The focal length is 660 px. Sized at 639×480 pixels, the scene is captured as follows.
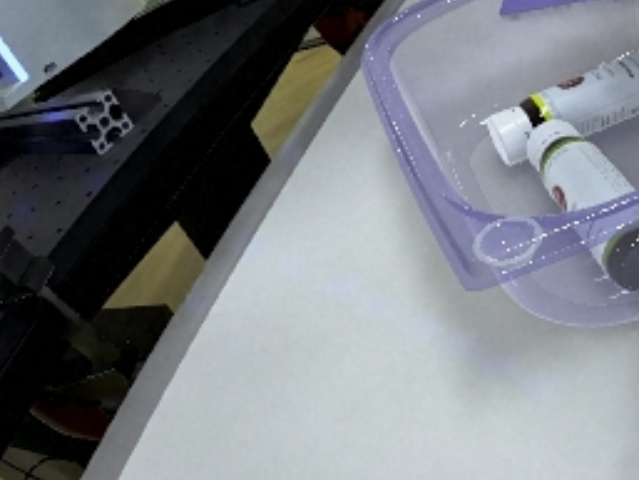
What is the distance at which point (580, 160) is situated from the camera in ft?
0.680

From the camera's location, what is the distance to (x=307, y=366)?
23.0 centimetres

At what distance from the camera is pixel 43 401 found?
0.365 meters

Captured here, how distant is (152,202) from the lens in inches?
15.21

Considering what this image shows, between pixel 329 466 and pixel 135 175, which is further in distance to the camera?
pixel 135 175

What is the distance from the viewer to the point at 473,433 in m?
0.179

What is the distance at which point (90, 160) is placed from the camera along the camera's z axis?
0.405 metres

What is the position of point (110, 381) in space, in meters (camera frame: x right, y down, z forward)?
(-0.114, 0.074, 0.341)

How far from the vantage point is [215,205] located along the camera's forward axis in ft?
1.664

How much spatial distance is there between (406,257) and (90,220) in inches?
7.31

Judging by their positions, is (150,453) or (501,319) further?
(150,453)

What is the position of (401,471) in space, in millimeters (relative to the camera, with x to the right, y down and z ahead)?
(23, 66, 180)

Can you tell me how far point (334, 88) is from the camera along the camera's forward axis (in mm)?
409

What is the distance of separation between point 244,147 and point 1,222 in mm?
211

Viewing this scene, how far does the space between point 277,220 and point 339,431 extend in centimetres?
13.5

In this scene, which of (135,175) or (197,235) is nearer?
(135,175)

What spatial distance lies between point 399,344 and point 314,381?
3.2cm
